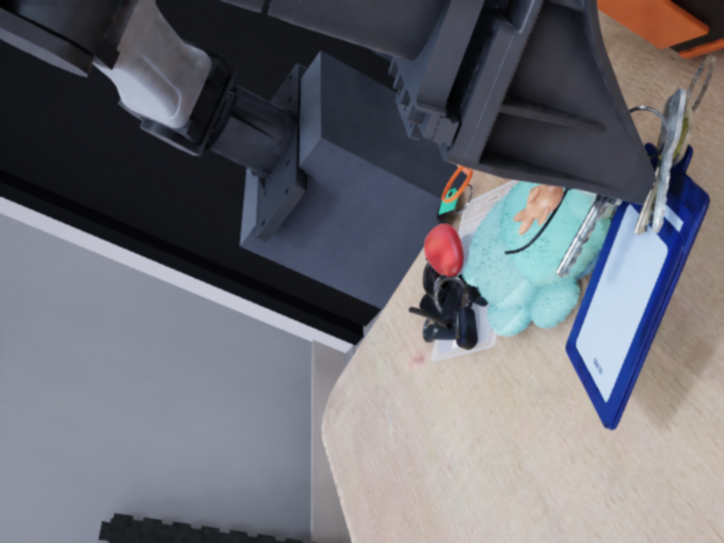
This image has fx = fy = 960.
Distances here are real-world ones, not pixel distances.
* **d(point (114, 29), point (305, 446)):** 178.4 cm.
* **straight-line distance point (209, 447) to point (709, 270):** 179.1 cm.
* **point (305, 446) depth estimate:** 228.2 cm.
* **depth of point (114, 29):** 58.9 cm.
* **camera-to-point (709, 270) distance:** 43.7 cm.
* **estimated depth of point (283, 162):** 84.2 cm.
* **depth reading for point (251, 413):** 225.0 cm.
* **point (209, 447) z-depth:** 211.4 cm.
